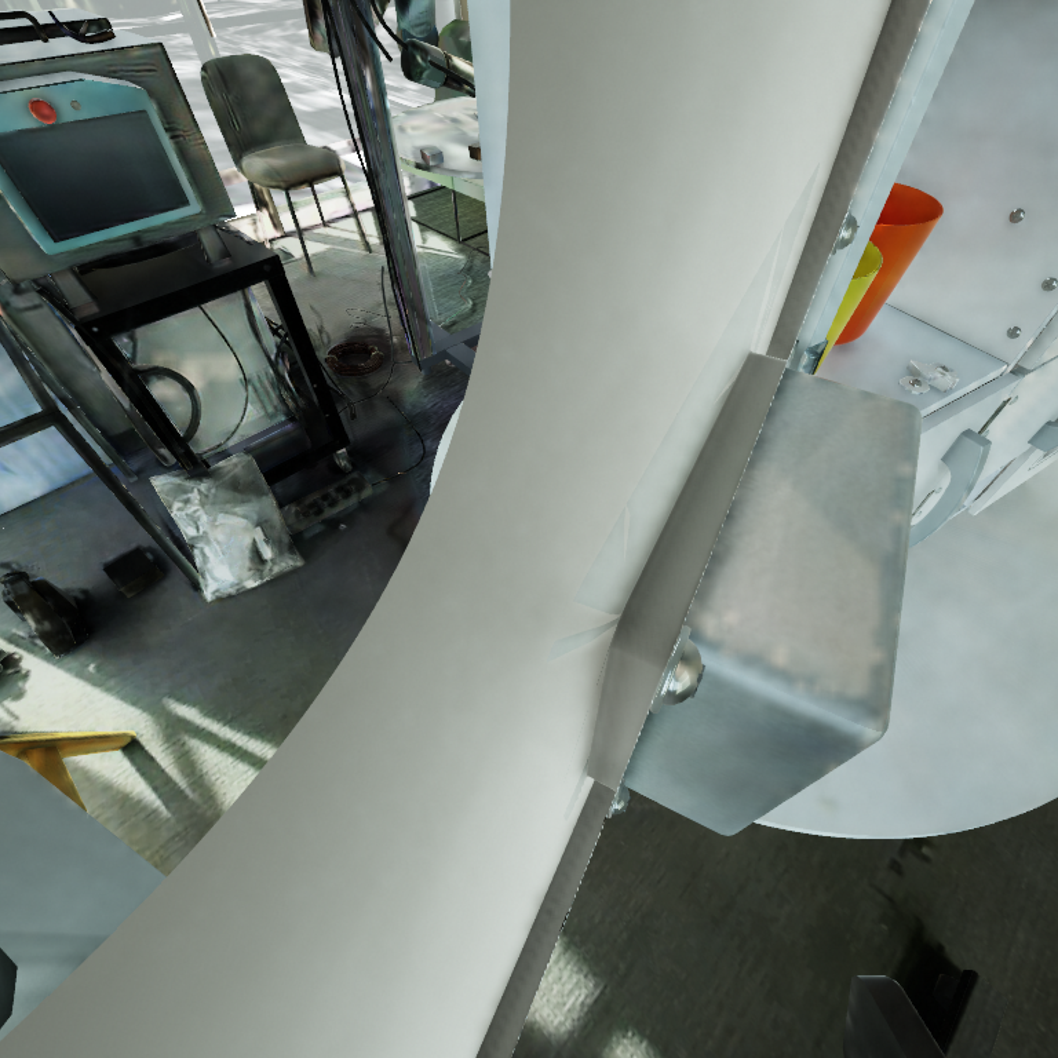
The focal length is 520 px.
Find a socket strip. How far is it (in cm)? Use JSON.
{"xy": [316, 510], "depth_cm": 168.3}
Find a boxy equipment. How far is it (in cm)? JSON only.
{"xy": [29, 143], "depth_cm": 89.5}
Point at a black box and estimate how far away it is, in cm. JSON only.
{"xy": [134, 565], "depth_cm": 154.4}
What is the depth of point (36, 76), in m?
0.91
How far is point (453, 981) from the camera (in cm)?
6.1
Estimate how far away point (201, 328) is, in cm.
134.9
